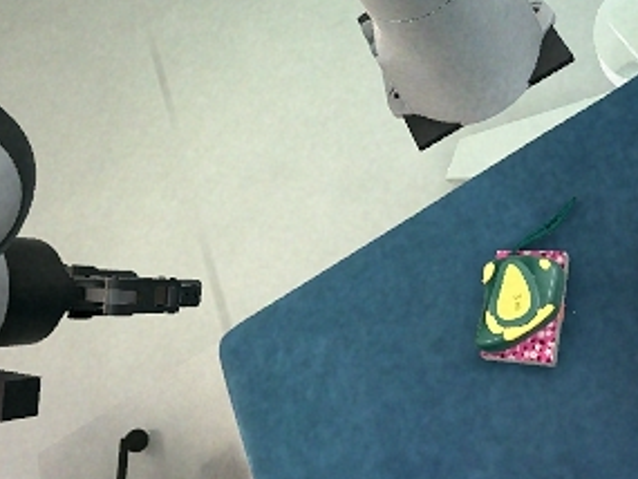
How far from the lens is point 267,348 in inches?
27.62

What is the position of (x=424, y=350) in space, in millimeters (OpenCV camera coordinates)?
(91, 95, 616)

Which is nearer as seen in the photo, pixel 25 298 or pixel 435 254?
pixel 25 298

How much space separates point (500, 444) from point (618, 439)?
91 millimetres

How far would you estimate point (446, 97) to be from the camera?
2.162 feet

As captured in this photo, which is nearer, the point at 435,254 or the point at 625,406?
the point at 625,406

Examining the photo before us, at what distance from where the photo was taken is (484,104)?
658 mm

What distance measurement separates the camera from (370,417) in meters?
0.62

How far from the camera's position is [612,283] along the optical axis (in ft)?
1.81

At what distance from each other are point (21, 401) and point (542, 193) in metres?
0.43

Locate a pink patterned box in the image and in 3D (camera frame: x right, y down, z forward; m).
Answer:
[540,343], at (0.174, 0.082, 0.550)

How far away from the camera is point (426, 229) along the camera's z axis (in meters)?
0.66

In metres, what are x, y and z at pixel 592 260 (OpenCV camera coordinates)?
(0.224, 0.018, 0.568)

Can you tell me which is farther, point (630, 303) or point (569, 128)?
point (569, 128)

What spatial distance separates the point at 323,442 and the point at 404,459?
0.258 ft

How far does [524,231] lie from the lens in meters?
0.61

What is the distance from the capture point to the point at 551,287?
1.750 feet

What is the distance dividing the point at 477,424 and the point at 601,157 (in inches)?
9.83
